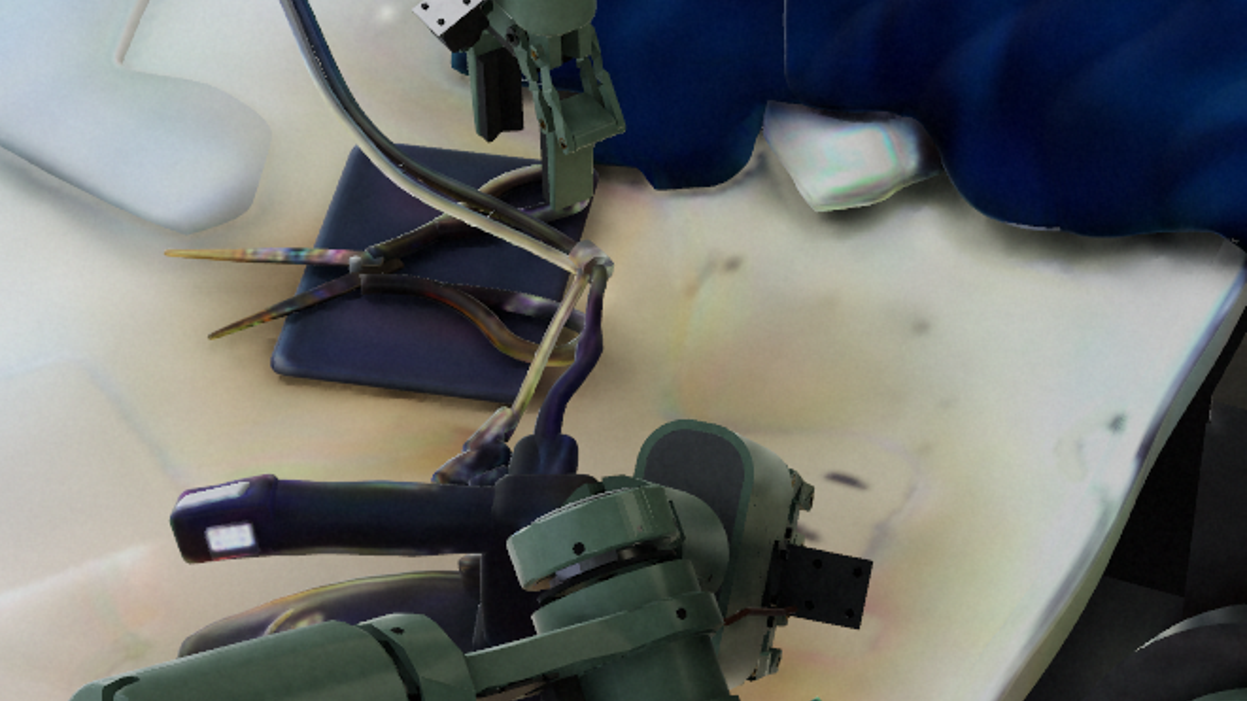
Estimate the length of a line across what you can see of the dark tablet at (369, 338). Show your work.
Real size ≈ 11.4 cm
Edges: (281, 327), (509, 356)
Size in the image = √((509 − 281)² + (356 − 327)²) = 230 px
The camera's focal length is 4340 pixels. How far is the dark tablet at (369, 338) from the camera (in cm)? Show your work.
Depth = focal length × real size ÷ size in the image = 4340 × 11.4 ÷ 230 = 215.1 cm
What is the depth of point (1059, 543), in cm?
201.2
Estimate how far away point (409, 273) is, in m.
2.17
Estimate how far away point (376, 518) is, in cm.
182.8
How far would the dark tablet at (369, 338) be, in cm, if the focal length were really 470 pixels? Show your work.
Depth = focal length × real size ÷ size in the image = 470 × 11.4 ÷ 230 = 23.3 cm
